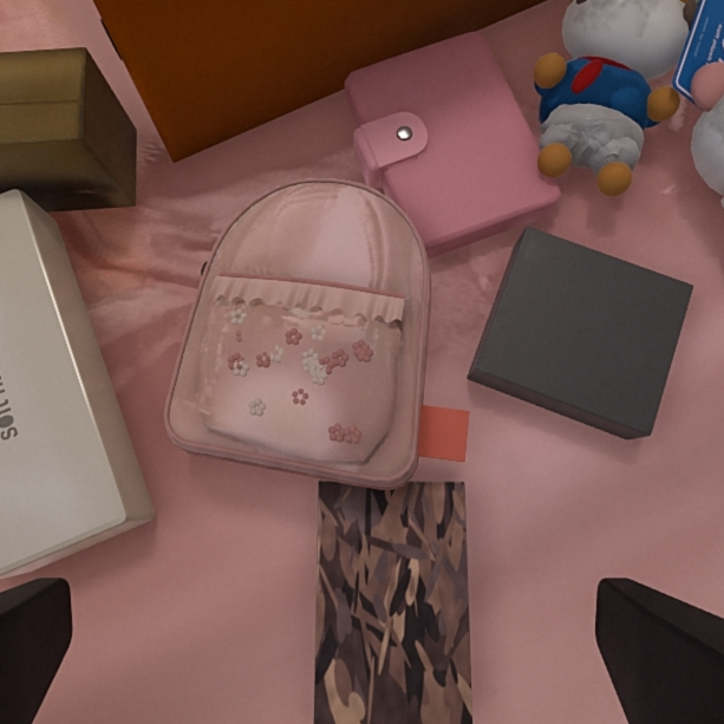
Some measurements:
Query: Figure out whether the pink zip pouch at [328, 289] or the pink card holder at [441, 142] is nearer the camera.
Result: The pink zip pouch
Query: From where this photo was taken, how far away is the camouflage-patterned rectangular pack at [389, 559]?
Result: About 22.0 centimetres
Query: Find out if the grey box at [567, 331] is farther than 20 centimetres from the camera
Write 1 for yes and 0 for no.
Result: 1
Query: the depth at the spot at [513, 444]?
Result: About 25.0 centimetres
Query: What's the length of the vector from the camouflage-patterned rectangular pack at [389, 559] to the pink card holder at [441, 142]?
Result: About 17.3 centimetres
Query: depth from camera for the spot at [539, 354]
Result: About 23.6 centimetres
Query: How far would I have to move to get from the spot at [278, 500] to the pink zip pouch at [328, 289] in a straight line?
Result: About 9.2 centimetres
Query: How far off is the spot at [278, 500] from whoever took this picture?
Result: About 24.5 centimetres
